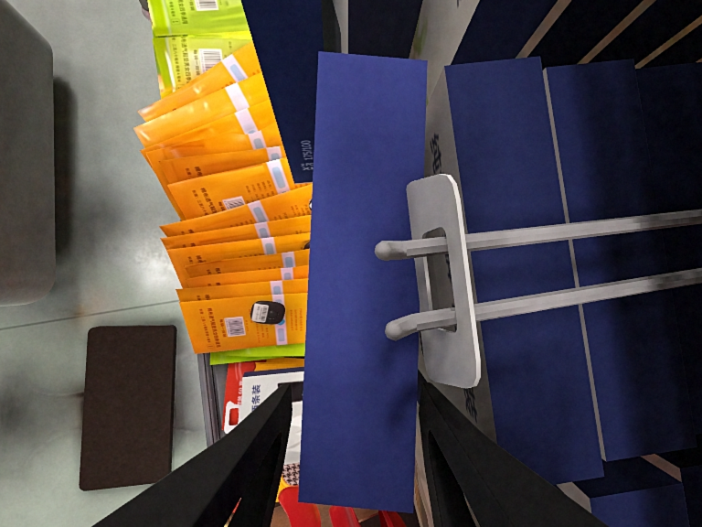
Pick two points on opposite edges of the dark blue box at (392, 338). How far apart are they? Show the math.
Physical span ≈ 12.6 cm
Edges: (385, 510), (406, 58)
Span in pixels = √((406 − 385)² + (510 − 58)²) = 452 px
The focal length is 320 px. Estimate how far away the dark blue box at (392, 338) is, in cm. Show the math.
Distance from the camera = focal length × physical span ÷ span in pixels = 320 × 12.6 ÷ 452 = 8.9 cm
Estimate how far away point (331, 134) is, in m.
0.090
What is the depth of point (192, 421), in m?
0.644
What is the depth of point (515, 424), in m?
0.092
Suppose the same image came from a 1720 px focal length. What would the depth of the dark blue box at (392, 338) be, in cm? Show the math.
Distance from the camera = focal length × physical span ÷ span in pixels = 1720 × 12.6 ÷ 452 = 47.9 cm
